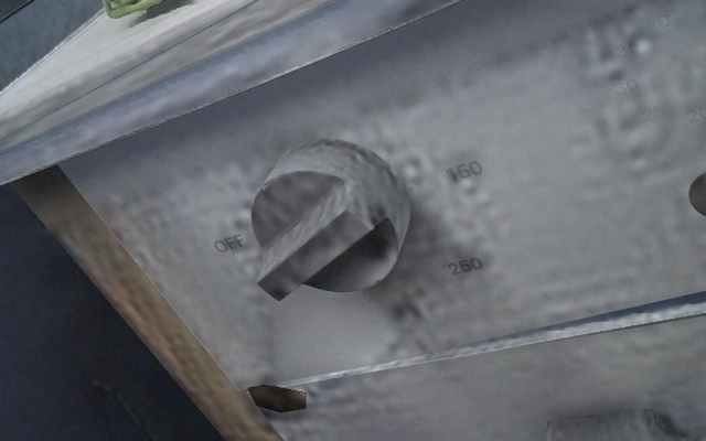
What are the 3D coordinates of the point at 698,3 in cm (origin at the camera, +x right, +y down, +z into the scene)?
(6.8, -4.2, 16.2)

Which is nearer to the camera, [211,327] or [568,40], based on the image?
[568,40]

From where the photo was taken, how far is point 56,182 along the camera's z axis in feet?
0.815

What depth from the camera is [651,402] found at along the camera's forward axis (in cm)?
22.8

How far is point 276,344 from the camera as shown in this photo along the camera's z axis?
0.264 m

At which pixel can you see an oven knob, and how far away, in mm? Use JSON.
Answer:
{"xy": [309, 232], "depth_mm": 201}

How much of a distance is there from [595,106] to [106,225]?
0.491ft

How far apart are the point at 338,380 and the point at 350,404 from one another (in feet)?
0.036

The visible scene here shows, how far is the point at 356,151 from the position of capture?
20.4 cm

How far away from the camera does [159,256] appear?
25.4 cm

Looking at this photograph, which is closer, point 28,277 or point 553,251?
point 553,251

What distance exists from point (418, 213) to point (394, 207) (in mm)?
14

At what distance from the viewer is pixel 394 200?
7.97 inches

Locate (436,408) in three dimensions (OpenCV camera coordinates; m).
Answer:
(0.026, 0.058, 0.256)

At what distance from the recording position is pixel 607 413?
0.771 ft

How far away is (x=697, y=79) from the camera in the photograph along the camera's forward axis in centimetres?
17.1

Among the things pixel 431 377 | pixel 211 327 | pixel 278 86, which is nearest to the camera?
pixel 278 86

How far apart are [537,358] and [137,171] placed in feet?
0.408
